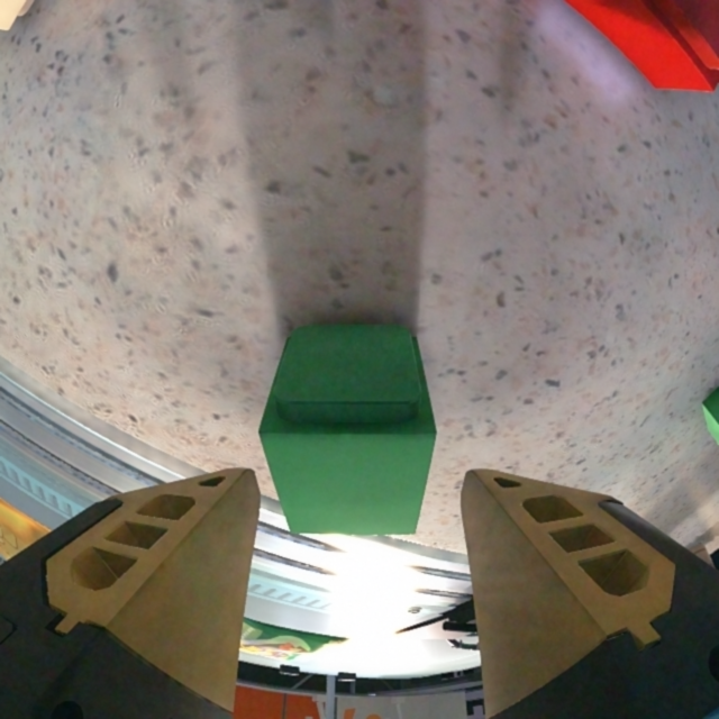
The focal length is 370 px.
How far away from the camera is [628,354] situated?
0.296ft

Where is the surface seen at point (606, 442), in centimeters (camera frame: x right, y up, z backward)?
(9.2, -3.1, -11.3)

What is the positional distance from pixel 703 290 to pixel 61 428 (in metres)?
0.25

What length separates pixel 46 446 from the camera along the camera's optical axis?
0.12 meters

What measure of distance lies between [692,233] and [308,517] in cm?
12.6

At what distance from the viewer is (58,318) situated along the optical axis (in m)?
0.09

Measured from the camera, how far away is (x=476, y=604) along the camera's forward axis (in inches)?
2.79

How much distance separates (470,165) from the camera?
0.06 metres

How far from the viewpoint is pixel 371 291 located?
81mm

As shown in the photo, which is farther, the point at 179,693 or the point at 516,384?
the point at 516,384

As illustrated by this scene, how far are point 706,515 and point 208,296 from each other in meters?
0.35

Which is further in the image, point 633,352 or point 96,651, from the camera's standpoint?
point 633,352

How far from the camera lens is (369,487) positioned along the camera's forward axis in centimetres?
7.1

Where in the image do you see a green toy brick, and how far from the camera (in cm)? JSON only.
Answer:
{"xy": [380, 437], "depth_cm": 6.3}

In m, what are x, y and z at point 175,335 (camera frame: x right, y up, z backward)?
(-0.049, 0.006, -0.089)

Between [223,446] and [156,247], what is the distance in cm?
6.8

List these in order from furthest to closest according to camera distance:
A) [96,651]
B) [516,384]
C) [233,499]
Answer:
[516,384] > [233,499] > [96,651]

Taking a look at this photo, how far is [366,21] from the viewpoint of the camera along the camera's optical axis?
0.156 feet
